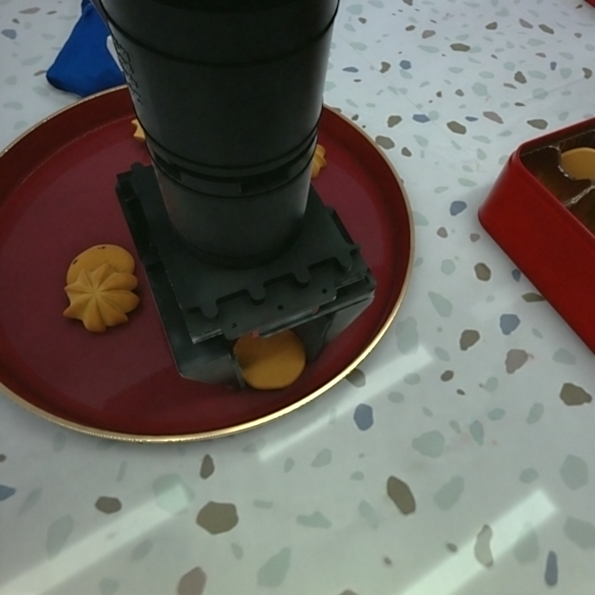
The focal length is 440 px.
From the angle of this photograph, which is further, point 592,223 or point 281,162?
point 592,223

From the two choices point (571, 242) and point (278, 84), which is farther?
point (571, 242)

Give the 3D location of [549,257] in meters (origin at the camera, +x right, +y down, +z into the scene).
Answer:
(0.166, -0.027, 0.290)

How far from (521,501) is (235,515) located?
0.509 feet

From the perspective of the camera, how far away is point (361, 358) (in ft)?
0.81

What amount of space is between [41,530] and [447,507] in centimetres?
21.1

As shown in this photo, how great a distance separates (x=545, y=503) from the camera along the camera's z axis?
240 millimetres

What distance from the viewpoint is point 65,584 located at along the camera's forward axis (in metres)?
0.21

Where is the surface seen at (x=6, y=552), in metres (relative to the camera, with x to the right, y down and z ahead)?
(-0.144, 0.127, 0.218)

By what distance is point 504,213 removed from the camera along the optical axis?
1.024 feet

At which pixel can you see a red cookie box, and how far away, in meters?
(554,230), 0.279 meters

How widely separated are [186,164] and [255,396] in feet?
0.54

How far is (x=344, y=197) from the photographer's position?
1.117 feet

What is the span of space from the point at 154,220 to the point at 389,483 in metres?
0.18

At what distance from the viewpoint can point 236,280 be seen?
0.580 feet

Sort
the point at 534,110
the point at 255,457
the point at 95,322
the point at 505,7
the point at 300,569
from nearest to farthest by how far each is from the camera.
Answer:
1. the point at 300,569
2. the point at 255,457
3. the point at 95,322
4. the point at 534,110
5. the point at 505,7

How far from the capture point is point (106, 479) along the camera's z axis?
0.778ft

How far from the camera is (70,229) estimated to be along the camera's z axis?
12.35 inches
